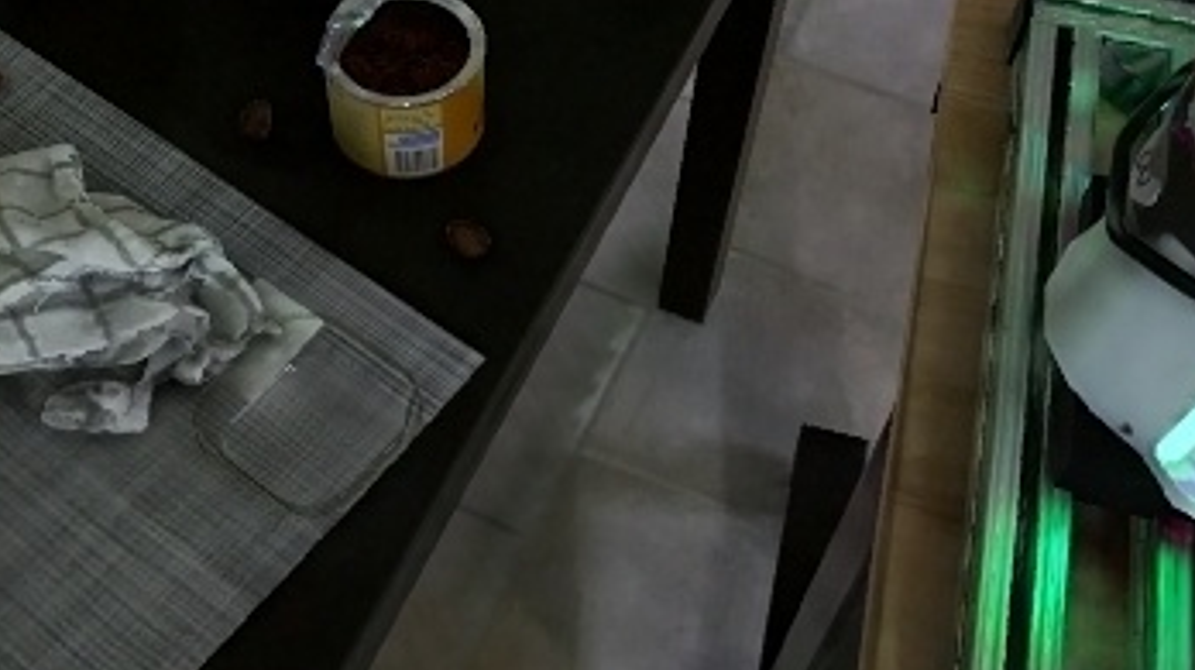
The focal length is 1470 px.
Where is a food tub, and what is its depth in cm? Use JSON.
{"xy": [424, 132], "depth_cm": 75.5}
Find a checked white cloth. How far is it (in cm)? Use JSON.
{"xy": [12, 266], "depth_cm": 66.9}
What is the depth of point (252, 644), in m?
0.635
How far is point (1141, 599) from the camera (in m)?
0.652
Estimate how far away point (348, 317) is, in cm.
73.1
